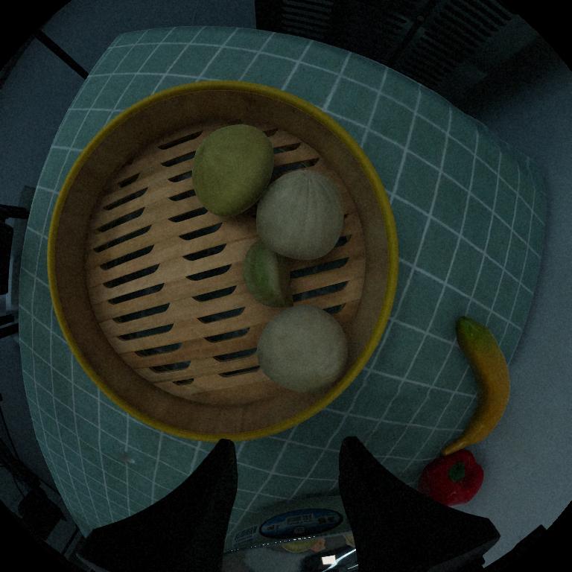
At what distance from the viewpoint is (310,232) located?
0.365ft

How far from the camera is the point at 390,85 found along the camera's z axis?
0.527 ft

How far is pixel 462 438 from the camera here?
20.1cm

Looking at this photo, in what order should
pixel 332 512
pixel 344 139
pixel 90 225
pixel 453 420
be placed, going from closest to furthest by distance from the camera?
pixel 344 139 → pixel 90 225 → pixel 332 512 → pixel 453 420

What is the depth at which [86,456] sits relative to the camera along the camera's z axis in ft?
0.647

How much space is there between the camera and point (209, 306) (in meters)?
0.155

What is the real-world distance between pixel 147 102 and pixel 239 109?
59mm

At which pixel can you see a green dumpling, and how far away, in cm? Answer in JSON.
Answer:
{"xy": [264, 264], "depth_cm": 13.6}

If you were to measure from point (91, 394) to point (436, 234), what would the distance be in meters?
0.371

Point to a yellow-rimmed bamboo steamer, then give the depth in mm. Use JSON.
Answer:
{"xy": [119, 146], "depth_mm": 121}

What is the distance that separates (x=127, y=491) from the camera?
0.676 feet

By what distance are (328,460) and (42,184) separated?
423mm

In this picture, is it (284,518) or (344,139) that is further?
(284,518)

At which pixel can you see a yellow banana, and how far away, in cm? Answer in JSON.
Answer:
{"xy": [482, 346], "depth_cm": 16.6}

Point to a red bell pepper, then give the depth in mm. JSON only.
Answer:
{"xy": [448, 473], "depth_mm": 176}

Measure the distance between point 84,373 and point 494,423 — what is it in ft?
1.461

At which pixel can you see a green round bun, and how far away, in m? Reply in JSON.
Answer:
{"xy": [244, 170], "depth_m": 0.104}

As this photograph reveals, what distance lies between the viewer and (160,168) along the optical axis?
14.3 centimetres

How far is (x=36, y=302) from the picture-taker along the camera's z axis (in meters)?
0.172

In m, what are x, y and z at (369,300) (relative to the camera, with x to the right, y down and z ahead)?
(0.050, 0.009, 0.144)

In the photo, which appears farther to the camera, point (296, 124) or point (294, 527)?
point (294, 527)

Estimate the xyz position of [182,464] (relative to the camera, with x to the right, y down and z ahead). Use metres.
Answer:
(-0.109, 0.189, 0.197)
